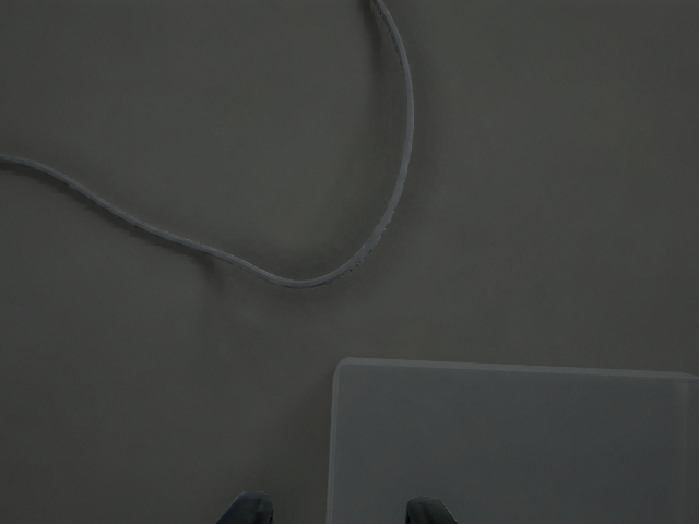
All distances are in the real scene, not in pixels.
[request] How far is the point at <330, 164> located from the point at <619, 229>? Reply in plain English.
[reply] The vector from the point at <330, 164> to the point at <619, 229> has a length of 7.6 cm.
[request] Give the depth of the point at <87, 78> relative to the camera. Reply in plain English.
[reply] From the viewpoint of this photo, the point at <87, 78> is 15.8 cm away.
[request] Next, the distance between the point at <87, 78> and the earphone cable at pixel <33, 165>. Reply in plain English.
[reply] In the real scene, the point at <87, 78> and the earphone cable at pixel <33, 165> are separated by 2.6 cm, point to point.
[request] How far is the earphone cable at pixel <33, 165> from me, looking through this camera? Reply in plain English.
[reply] By my estimate, the earphone cable at pixel <33, 165> is 15.5 cm from the camera.
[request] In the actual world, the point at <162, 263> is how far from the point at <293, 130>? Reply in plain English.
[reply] The straight-line distance between the point at <162, 263> and the point at <293, 130> is 4.7 cm.
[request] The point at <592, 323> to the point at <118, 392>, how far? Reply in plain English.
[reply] The distance from the point at <592, 323> to the point at <118, 392> is 12.1 cm.
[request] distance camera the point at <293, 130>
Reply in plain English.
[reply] The camera's distance to the point at <293, 130> comes out to 15.7 cm.
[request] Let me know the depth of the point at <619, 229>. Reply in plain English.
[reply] The depth of the point at <619, 229> is 15.6 cm.
